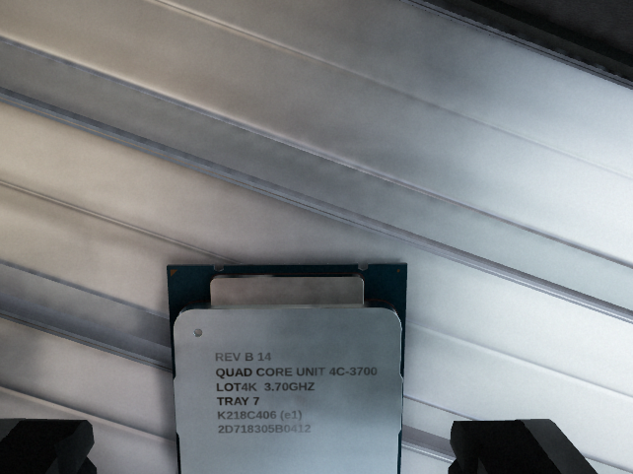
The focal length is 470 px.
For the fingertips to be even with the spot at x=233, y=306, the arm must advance 1.2 cm.
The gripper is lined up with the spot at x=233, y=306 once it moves 0.8 cm to the left and 2.0 cm up.
